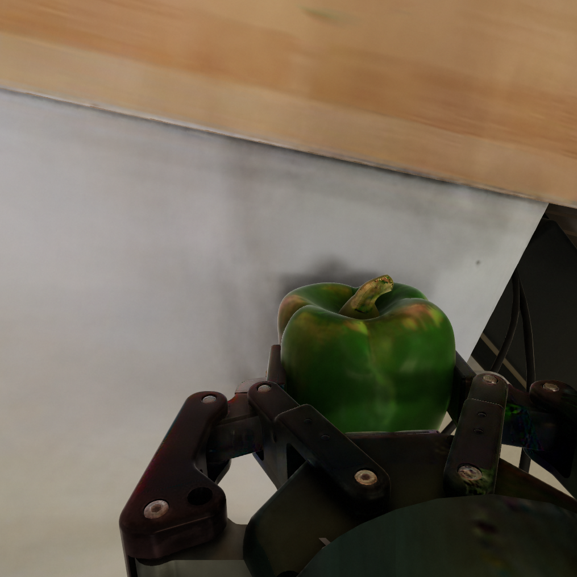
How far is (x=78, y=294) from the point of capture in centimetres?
23.4

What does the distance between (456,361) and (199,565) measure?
11.9cm

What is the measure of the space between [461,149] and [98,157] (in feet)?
0.565

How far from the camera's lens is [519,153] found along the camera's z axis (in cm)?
19.2

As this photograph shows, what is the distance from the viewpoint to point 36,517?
0.276 meters

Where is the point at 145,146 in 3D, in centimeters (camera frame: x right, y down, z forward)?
(-6.9, -6.9, 21.2)

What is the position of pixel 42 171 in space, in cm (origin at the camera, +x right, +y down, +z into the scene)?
(-12.0, -5.7, 21.7)

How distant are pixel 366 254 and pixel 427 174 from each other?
0.051 m

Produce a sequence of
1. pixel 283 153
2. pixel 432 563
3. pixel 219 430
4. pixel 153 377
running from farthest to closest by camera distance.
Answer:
pixel 153 377
pixel 283 153
pixel 219 430
pixel 432 563

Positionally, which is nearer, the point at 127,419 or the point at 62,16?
the point at 62,16

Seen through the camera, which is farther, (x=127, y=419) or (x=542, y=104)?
(x=127, y=419)

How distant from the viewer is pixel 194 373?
247mm

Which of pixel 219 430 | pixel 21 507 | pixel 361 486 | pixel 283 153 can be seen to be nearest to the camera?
pixel 361 486

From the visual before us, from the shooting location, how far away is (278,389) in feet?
0.503

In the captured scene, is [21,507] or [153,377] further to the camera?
[21,507]

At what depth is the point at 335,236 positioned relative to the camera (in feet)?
0.734

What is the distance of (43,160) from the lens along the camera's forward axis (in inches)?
8.46

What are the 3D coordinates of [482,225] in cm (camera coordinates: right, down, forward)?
(10.1, -3.3, 22.1)

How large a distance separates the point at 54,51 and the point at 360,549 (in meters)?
0.211

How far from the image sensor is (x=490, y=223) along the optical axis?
22.0 cm

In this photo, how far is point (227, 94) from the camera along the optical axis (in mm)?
187

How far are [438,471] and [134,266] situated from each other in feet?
0.580

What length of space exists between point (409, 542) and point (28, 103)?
236mm
